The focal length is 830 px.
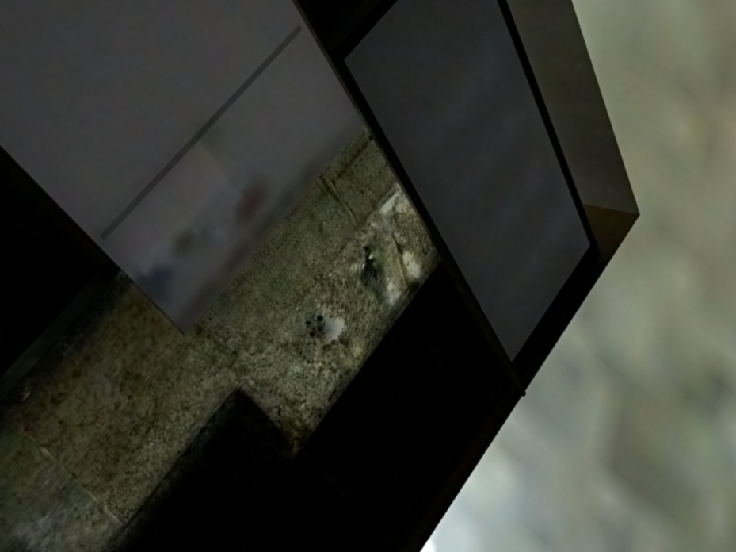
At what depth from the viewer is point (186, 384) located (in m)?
2.238

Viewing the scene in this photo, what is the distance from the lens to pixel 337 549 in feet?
9.408

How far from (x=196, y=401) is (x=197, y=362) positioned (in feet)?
0.379

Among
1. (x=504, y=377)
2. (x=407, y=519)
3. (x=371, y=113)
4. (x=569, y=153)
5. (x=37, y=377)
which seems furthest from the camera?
(x=569, y=153)

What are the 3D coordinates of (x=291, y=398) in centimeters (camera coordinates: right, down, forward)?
(-23.5, 37.5, 252.6)

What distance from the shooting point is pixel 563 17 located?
314.6 centimetres

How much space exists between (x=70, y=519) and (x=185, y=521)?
0.362 metres

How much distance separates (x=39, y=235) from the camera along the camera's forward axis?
185.8 centimetres

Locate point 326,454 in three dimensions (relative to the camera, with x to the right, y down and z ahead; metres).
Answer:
(-0.137, 0.580, 2.693)

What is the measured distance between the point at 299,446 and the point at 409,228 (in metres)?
0.790

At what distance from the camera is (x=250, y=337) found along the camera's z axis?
92.85 inches

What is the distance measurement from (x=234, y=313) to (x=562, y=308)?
1.796m

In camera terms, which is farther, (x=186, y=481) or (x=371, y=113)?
(x=371, y=113)

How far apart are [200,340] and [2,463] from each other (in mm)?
573

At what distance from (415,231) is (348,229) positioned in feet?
1.017

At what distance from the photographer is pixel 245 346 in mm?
2352

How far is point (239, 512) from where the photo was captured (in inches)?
97.77

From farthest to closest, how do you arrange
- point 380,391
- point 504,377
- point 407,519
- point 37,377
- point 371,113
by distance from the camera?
point 504,377, point 407,519, point 380,391, point 371,113, point 37,377

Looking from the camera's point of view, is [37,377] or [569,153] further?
[569,153]

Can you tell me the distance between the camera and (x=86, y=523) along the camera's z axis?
2117 millimetres

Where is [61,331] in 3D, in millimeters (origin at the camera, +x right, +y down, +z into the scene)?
(-743, 133, 1997)

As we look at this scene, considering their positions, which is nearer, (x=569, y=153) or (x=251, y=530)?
(x=251, y=530)

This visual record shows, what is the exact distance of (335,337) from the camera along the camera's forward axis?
260.1 centimetres
